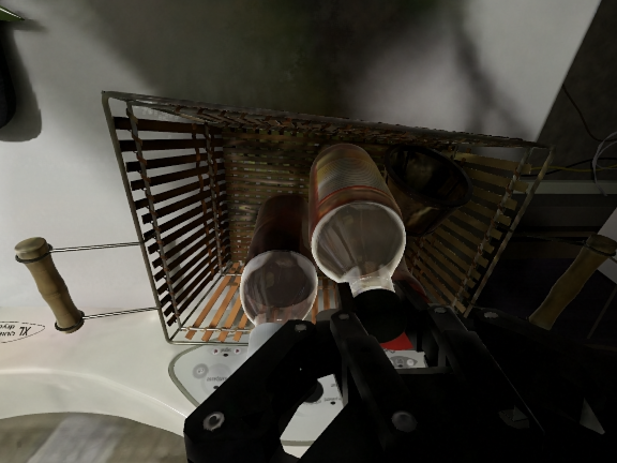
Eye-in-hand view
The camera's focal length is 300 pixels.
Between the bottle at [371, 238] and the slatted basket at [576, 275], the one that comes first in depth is the bottle.
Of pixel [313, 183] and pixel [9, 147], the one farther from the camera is pixel [9, 147].
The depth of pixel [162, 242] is 27.6 cm.
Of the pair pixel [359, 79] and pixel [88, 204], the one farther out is pixel [88, 204].
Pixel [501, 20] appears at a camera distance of 25.3 cm.
